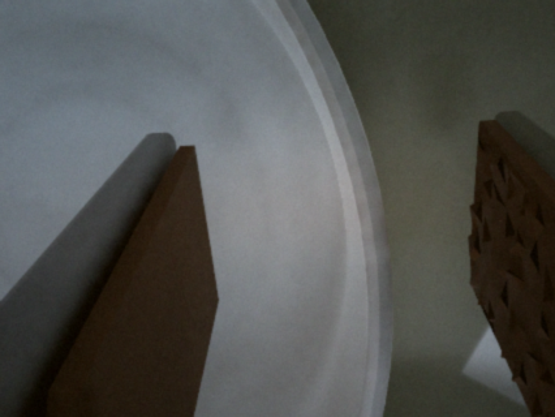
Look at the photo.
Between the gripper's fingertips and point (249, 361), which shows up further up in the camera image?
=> the gripper's fingertips
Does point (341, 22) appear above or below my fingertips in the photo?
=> above
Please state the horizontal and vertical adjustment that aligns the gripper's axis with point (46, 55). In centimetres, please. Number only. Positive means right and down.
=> (-6.0, -1.1)
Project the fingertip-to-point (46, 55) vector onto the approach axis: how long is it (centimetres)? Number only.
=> 6.0
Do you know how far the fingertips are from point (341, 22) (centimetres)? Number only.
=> 5.8
